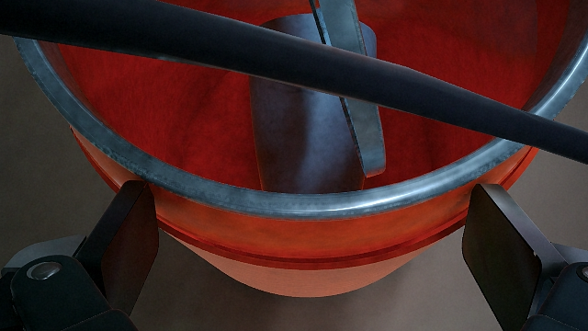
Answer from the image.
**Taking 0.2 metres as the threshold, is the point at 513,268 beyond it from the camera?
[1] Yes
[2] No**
2

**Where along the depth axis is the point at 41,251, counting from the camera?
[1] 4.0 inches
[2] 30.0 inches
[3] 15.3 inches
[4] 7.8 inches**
1

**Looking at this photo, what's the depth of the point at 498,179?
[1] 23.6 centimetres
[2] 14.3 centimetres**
2

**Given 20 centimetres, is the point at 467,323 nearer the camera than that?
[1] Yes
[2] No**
2

